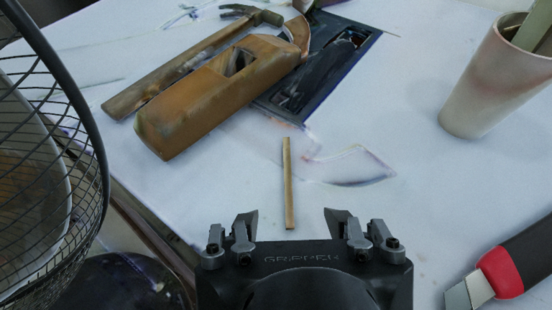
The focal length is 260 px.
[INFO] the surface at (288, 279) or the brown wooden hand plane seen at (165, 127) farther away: The brown wooden hand plane seen at (165, 127)
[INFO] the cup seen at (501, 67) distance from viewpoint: 9.2 in
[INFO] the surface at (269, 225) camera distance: 10.3 in
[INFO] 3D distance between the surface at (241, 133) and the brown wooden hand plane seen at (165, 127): 3.6 in
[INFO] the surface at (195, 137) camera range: 12.1 in
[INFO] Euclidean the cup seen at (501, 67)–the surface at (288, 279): 10.9 in
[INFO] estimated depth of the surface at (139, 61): 16.4 in
